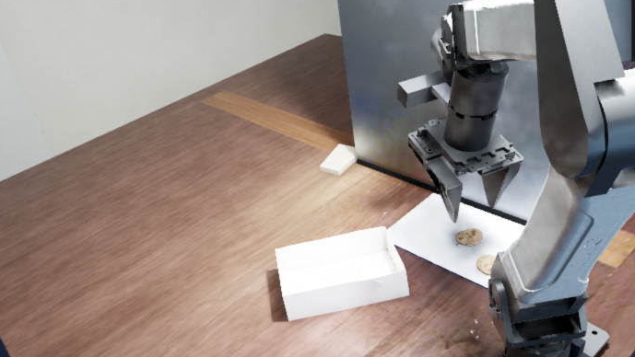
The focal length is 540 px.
Operator: Estimate how far the surface at x=273, y=119 lies from the white box located at x=303, y=290 in the physical scene.
[A] 130.3 cm
[B] 59.5 cm
Robot: [B] 59.5 cm
Operator: what is distance of the small flat box located at x=340, y=165 to the camera
[A] 218.1 cm
[B] 24.0 cm
[C] 104.6 cm
[D] 50.1 cm
Robot: [C] 104.6 cm
Operator: How much farther away does the surface at x=220, y=145 sit than the white box located at x=303, y=290?
[A] 28.0 cm
[B] 18.3 cm
[C] 42.9 cm
Robot: [C] 42.9 cm
Operator: Which one is closer up, the surface at x=464, y=67 or the surface at x=273, y=119?
[A] the surface at x=273, y=119
[B] the surface at x=464, y=67
Robot: [B] the surface at x=464, y=67
Operator: In this picture, how far from the camera is the surface at x=464, y=270?
[A] 149.0 cm
[B] 40.1 cm
[C] 77.3 cm
[D] 287.2 cm
Robot: [C] 77.3 cm
Operator: Find the distance between the small flat box located at x=340, y=165 and the surface at x=464, y=270.
[A] 35.3 cm
[B] 52.5 cm
Robot: [A] 35.3 cm
